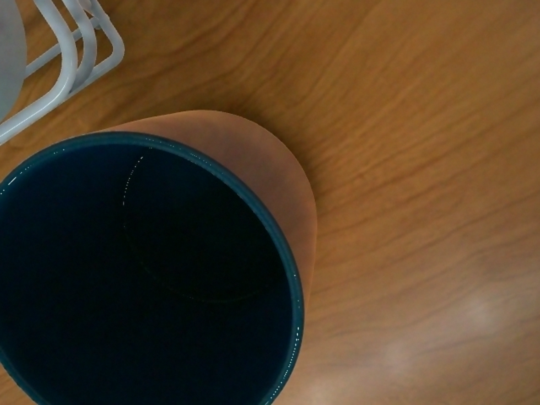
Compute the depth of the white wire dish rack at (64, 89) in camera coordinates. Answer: About 140 mm from the camera.
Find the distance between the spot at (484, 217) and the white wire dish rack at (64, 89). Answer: Around 153 mm, point to point.
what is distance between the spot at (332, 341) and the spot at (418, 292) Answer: They're about 41 mm apart.
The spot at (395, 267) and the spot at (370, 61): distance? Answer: Estimated: 80 mm.
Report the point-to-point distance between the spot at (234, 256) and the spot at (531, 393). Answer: I'd say 131 mm.
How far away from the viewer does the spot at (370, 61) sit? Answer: Roughly 205 mm.
